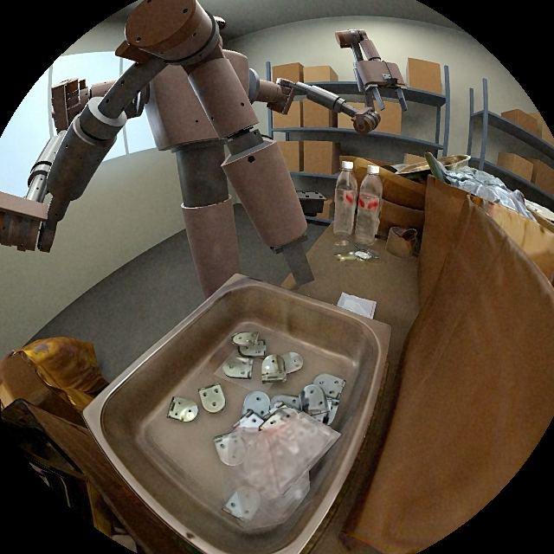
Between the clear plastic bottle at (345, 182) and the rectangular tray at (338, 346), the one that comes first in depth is the rectangular tray.
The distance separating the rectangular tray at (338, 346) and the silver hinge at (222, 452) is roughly 214 millimetres.
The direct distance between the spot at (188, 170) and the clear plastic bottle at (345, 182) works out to 450 millimetres.
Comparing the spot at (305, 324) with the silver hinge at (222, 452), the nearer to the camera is the silver hinge at (222, 452).
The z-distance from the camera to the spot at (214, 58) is 116 millimetres.
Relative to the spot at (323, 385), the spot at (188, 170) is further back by 278 millimetres.
